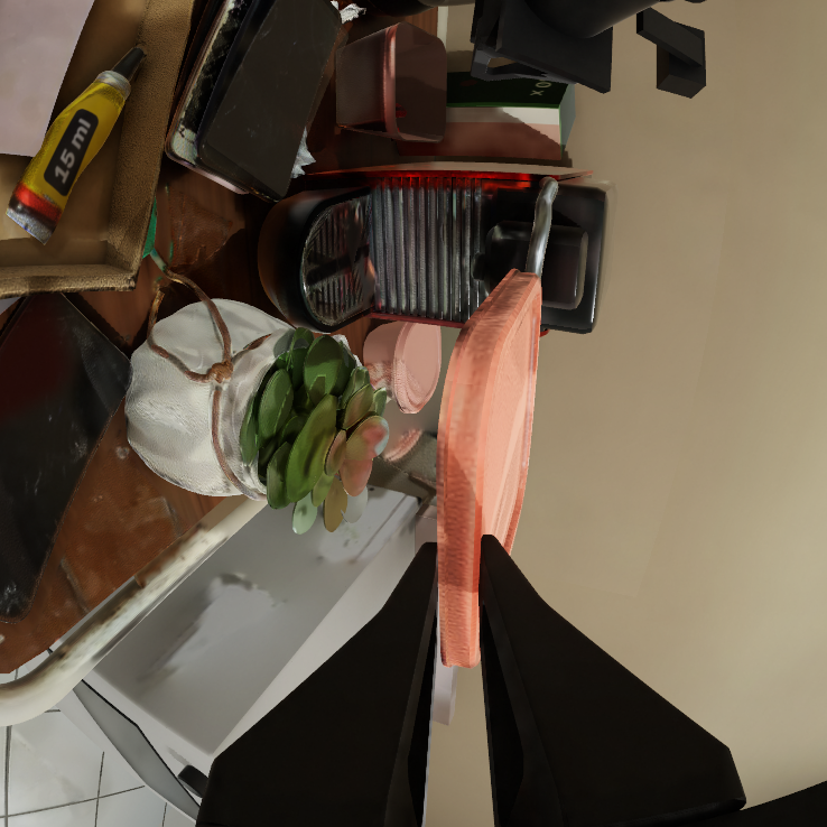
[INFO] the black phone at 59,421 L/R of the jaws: left
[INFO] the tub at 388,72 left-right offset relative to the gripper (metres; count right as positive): -0.05
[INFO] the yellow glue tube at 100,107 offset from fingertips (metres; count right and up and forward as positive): [-0.15, +0.13, +0.11]
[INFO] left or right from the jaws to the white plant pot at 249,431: left
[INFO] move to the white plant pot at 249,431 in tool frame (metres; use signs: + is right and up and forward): [-0.09, -0.02, +0.10]
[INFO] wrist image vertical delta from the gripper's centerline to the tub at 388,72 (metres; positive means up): +0.16
